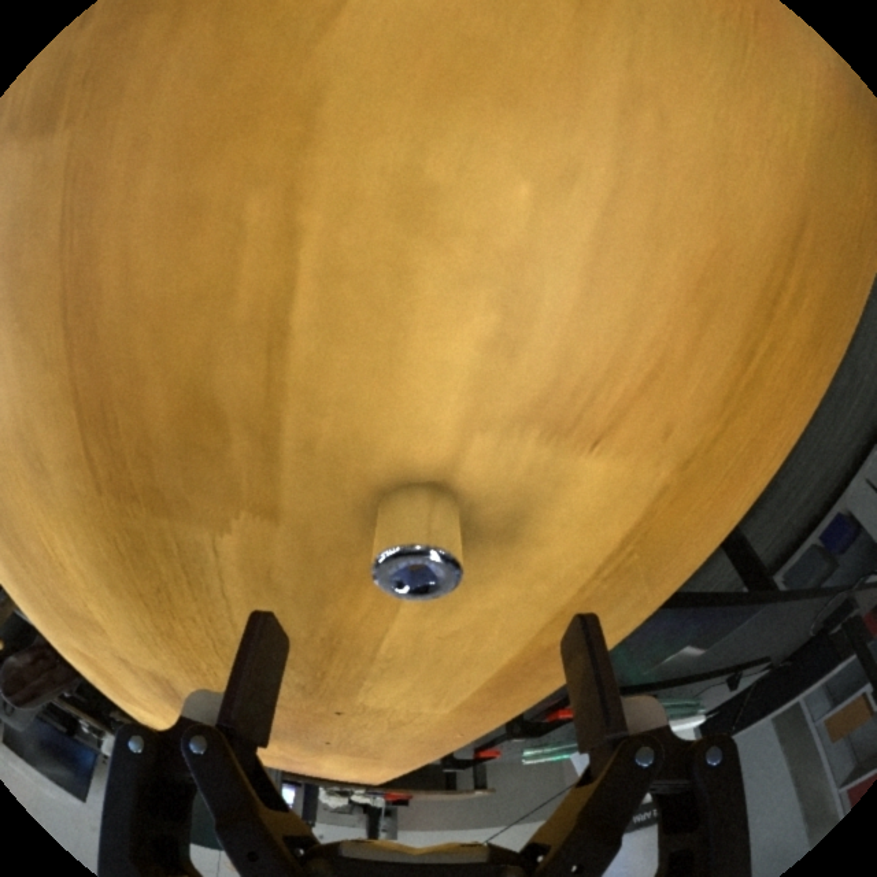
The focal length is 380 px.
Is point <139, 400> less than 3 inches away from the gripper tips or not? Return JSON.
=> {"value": false}
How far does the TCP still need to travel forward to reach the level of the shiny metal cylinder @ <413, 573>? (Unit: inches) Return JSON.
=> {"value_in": 0.3}
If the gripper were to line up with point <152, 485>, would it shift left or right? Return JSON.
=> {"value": "left"}
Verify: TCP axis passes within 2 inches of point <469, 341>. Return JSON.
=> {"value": false}
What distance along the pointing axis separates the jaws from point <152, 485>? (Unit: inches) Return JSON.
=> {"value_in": 1.1}
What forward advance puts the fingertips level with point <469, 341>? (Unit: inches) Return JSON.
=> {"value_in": 1.2}
